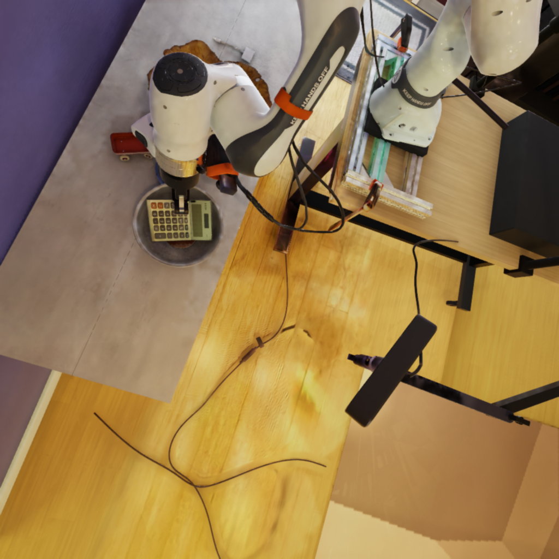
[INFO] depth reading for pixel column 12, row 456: 1.20 m
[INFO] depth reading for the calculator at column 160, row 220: 0.74 m
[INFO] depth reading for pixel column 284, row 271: 1.69 m
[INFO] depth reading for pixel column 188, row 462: 1.47 m
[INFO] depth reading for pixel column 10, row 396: 0.99 m
